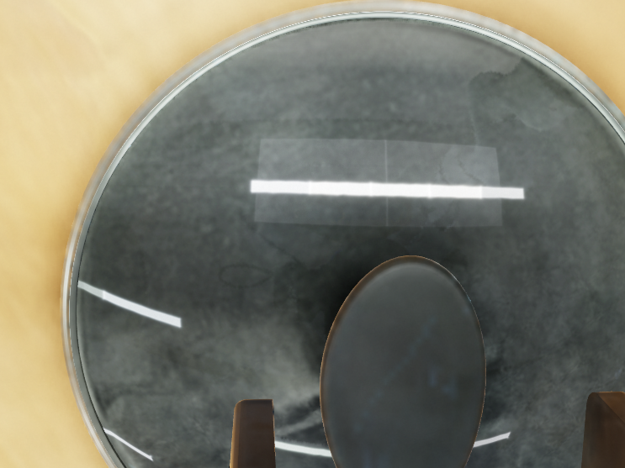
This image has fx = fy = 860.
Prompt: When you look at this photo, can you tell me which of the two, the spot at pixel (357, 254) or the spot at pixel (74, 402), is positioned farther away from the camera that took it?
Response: The spot at pixel (74, 402).

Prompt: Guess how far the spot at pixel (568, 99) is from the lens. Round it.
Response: 0.22m.

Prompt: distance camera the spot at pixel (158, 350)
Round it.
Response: 0.22m.

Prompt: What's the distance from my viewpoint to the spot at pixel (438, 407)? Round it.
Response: 0.19m.

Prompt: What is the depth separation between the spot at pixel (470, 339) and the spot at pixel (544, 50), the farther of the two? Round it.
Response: 0.03m.

